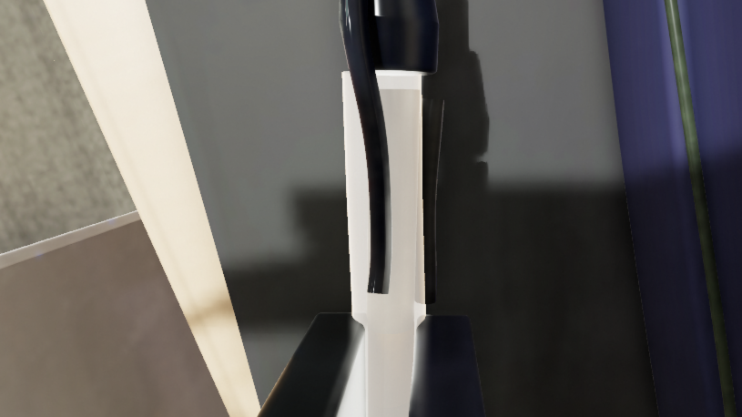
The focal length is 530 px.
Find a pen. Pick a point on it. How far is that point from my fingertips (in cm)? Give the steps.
Where the fingertips would meet: at (390, 382), depth ≈ 7.4 cm
Pen: at (380, 168), depth ≈ 5.9 cm
Ahead = object depth - fingertip depth = 5.9 - 7.4 = -1.5 cm
Right of the fingertips ≈ 0.0 cm
Down from the fingertips ≈ -3.0 cm
Total distance = sqrt(ahead^2 + right^2 + down^2) = sqrt((-1.5)^2 + 0.0^2 + (-3.0)^2) = 3.4 cm
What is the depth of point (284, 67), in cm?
9.8
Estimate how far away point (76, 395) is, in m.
0.230
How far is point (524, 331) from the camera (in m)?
0.105
